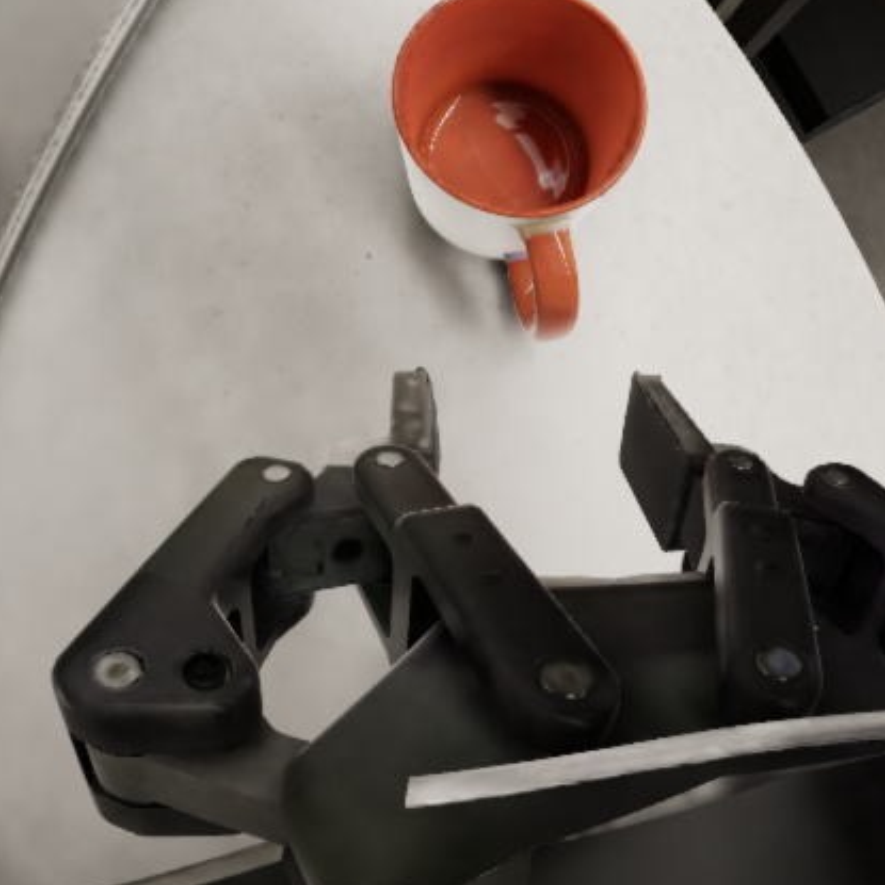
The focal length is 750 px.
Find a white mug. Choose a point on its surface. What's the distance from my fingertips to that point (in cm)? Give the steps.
Where the fingertips would meet: at (525, 410), depth ~ 17.0 cm
White mug: at (555, 73), depth ~ 28.1 cm
Forward = object depth - fingertip depth = 28.1 - 17.0 = 11.1 cm
Right of the fingertips ~ 4.1 cm
Down from the fingertips ~ -12.8 cm
Total distance = sqrt(forward**2 + right**2 + down**2) = sqrt(11.1**2 + 4.1**2 + (-12.8)**2) = 17.4 cm
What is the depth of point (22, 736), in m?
0.35
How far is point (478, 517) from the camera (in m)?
0.10
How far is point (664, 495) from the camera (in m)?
0.14
